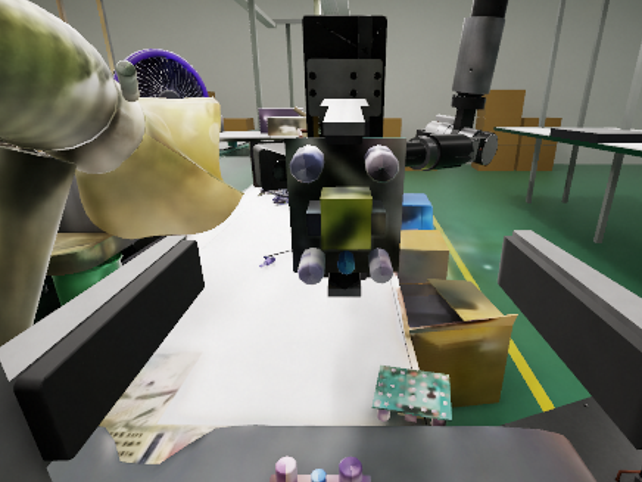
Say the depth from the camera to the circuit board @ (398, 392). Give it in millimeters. 251 mm.
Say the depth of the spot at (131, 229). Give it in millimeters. 343 mm.
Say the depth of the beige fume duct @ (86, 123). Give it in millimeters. 226 mm.
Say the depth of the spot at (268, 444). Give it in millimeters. 172 mm.
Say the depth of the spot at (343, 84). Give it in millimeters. 180 mm.
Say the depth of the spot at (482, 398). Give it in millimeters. 1189 mm.
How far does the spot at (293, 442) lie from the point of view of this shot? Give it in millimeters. 172 mm.
